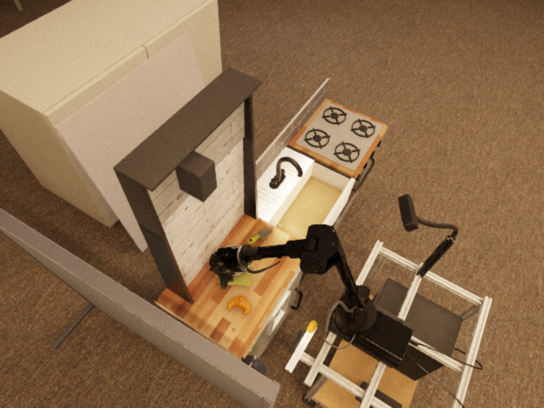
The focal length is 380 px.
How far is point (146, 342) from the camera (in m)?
1.51
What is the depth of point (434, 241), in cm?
184.1
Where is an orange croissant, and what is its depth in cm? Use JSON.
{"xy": [239, 299], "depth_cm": 105.5}
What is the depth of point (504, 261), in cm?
180.0
